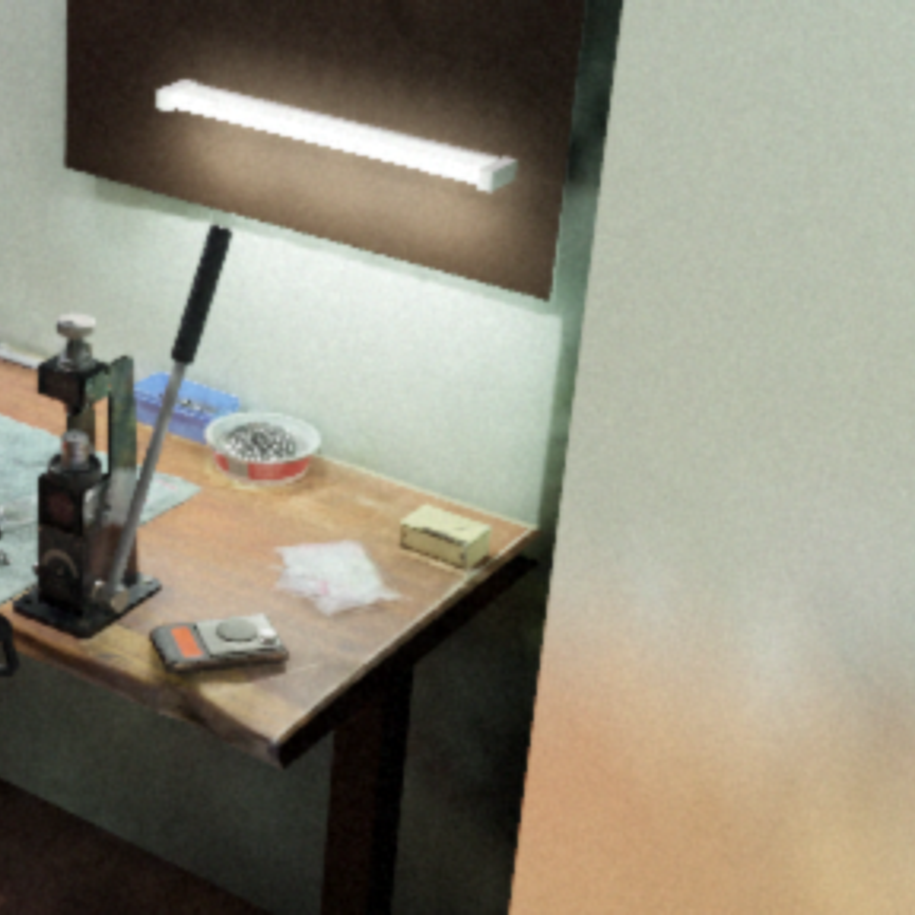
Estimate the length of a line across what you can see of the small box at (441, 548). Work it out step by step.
Physical size ~ 10.6 cm
Endpoints: (400, 545), (489, 552)
Size in pixels = sqrt((489 - 400)**2 + (552 - 545)**2) = 89 px
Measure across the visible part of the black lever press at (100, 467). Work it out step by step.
Physical size ~ 31.4 cm
Endpoints: (82, 637), (112, 362)
Size in pixels = sqrt((112 - 82)**2 + (637 - 362)**2) = 277 px
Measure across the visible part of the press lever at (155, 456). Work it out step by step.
Physical size ~ 44.0 cm
Endpoints: (108, 609), (226, 229)
Size in pixels = sqrt((226 - 108)**2 + (609 - 229)**2) = 398 px
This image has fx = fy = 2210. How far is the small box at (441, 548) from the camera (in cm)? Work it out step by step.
Distance from the camera = focal length * physical size / size in pixels = 2210 * 10.6 / 89 = 263.2 cm
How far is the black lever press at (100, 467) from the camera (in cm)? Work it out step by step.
Distance from the camera = focal length * physical size / size in pixels = 2210 * 31.4 / 277 = 250.5 cm
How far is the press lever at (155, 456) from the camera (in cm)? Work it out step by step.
Distance from the camera = focal length * physical size / size in pixels = 2210 * 44.0 / 398 = 244.3 cm
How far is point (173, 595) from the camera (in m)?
2.54
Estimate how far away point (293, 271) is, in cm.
280.4
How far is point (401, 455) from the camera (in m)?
2.80
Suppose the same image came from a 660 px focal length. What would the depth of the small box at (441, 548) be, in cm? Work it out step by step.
Distance from the camera = focal length * physical size / size in pixels = 660 * 10.6 / 89 = 78.6 cm
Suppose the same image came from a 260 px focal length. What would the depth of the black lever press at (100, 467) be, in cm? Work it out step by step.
Distance from the camera = focal length * physical size / size in pixels = 260 * 31.4 / 277 = 29.5 cm
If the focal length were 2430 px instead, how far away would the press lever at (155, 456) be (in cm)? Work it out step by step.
Distance from the camera = focal length * physical size / size in pixels = 2430 * 44.0 / 398 = 268.6 cm
